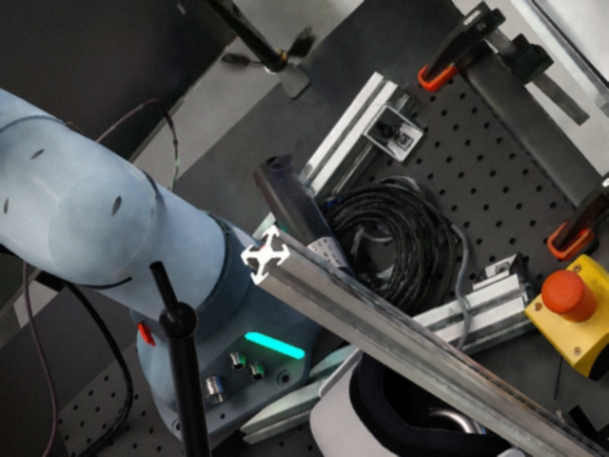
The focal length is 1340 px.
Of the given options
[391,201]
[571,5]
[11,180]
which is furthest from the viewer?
[391,201]

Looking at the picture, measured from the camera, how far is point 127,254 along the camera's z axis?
1.043m

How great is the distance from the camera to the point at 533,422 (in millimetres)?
1043

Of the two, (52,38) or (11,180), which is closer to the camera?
(11,180)

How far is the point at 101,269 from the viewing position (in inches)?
40.71

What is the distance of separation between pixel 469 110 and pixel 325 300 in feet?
1.755

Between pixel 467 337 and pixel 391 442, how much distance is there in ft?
0.530

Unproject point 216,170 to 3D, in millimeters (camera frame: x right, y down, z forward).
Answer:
(-102, -67, 1558)

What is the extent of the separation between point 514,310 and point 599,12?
27.4 centimetres

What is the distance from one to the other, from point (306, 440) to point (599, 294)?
34.0cm

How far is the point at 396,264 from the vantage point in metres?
1.292

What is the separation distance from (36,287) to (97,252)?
1.825 m

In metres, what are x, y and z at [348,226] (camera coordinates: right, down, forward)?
(0.044, -0.002, 1.342)

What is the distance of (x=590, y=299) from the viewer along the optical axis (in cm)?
111.6

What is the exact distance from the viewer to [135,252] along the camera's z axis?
105.7 cm

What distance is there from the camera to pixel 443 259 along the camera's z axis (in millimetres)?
1304

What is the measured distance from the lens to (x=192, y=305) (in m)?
1.209

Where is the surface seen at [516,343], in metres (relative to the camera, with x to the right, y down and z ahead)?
(0.194, 0.105, 1.232)

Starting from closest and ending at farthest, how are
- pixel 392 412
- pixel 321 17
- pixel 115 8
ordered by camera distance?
pixel 392 412 < pixel 115 8 < pixel 321 17

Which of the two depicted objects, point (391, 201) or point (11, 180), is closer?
point (11, 180)

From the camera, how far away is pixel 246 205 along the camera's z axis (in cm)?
150.7

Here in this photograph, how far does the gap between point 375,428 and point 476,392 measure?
0.140 metres
